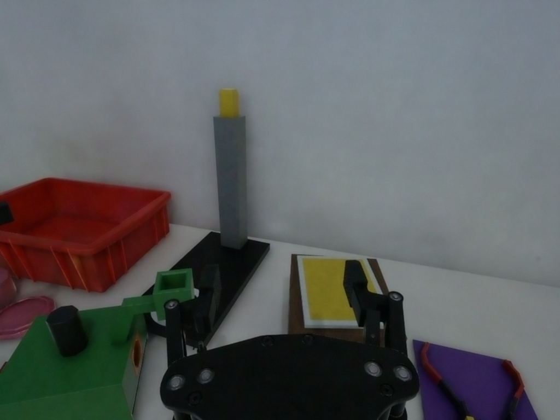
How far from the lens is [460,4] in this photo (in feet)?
1.052

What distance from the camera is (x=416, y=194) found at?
1.363 ft

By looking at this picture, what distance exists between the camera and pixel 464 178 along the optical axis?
391 mm

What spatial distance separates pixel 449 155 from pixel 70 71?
22.14 inches

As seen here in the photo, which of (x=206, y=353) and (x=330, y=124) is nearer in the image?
(x=206, y=353)

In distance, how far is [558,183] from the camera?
1.206 ft

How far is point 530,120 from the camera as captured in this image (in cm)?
34.8

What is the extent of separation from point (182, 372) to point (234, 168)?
1.032 ft

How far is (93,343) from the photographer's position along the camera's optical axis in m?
0.256

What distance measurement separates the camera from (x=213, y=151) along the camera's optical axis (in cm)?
46.5

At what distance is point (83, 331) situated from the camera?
0.249m

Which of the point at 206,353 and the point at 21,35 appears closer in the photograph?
the point at 206,353

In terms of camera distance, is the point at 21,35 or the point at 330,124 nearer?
the point at 330,124

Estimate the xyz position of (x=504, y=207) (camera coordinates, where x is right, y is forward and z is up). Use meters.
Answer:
(0.291, 0.394, 0.003)

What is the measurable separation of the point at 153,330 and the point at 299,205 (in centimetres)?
25.7

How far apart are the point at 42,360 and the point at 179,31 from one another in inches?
15.55

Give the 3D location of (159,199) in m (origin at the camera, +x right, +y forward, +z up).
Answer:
(-0.184, 0.464, 0.015)
